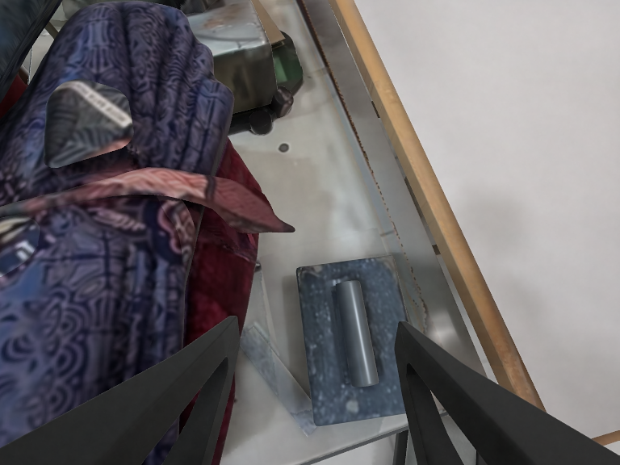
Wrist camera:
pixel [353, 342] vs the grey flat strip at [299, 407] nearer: pixel [353, 342]
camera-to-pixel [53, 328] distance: 11.5 centimeters
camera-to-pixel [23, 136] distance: 14.8 centimeters
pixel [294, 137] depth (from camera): 39.3 centimeters
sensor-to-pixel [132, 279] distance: 14.1 centimeters
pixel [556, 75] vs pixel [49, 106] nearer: pixel [49, 106]
